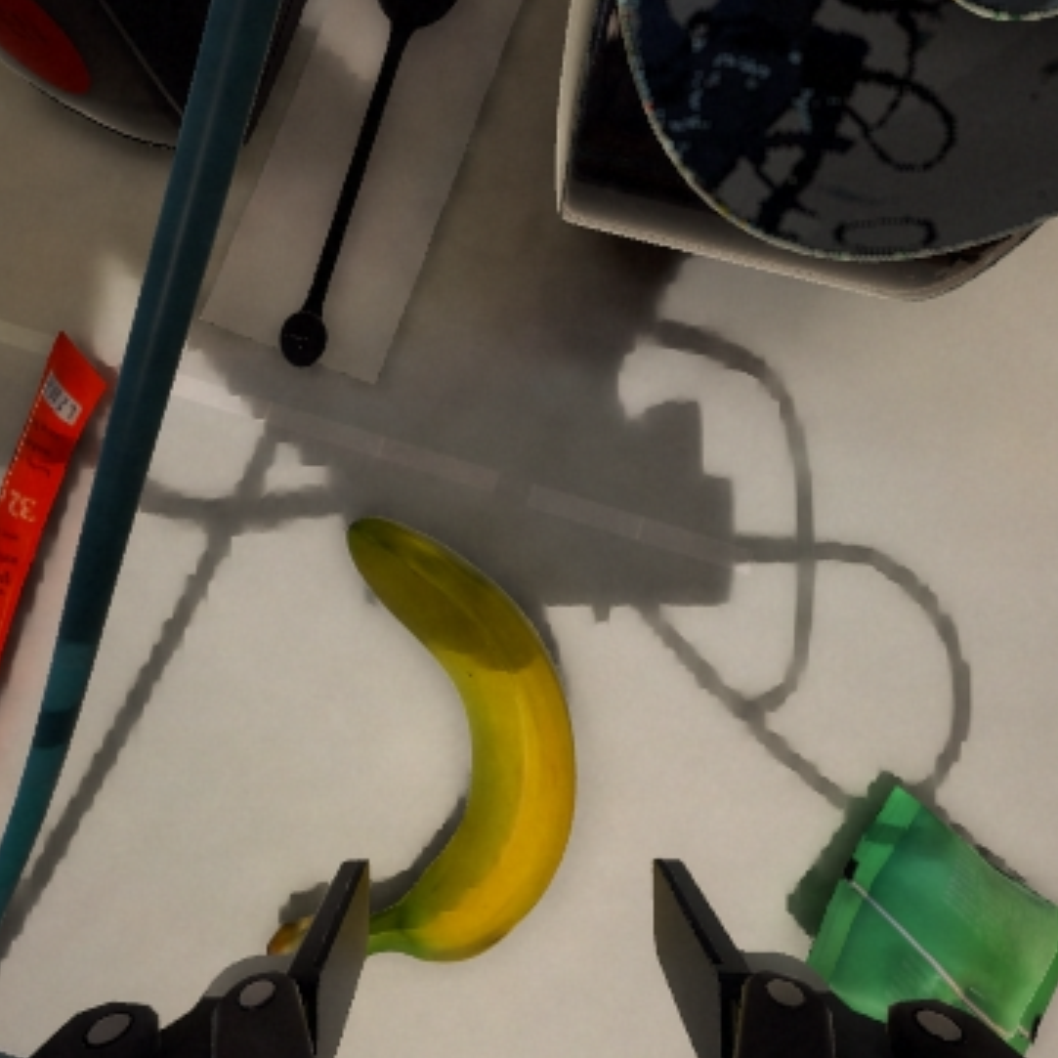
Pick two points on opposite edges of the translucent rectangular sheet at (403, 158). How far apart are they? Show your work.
Actual size ≈ 4.0 cm
Opposite edges: (372, 146), (454, 177)
Apparent size = sqrt((454 - 372)^2 + (177 - 146)^2) = 88 px
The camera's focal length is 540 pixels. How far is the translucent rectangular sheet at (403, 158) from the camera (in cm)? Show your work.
Depth = focal length * actual size / apparent size = 540 * 4.0 / 88 = 24.5 cm
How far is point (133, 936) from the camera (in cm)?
23.1
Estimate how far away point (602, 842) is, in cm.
23.0
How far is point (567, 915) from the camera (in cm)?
22.9
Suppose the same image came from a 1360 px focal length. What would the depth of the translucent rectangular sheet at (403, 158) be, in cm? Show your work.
Depth = focal length * actual size / apparent size = 1360 * 4.0 / 88 = 61.8 cm
